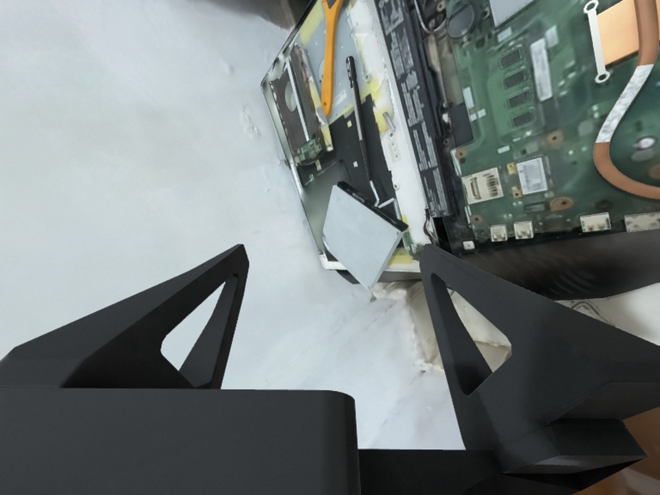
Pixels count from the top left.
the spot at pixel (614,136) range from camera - 152 millimetres
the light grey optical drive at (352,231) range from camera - 345 millimetres
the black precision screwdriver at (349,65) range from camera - 264 millimetres
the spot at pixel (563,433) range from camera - 52 millimetres
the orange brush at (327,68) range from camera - 290 millimetres
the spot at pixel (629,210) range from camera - 157 millimetres
